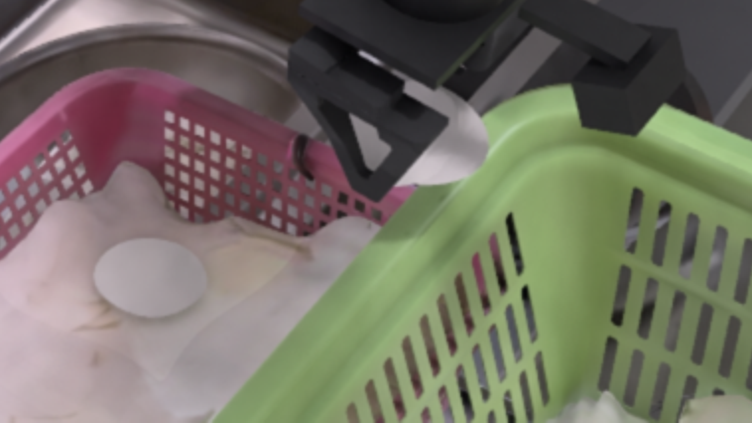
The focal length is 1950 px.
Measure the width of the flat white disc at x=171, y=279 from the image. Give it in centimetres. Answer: 6.3 centimeters.
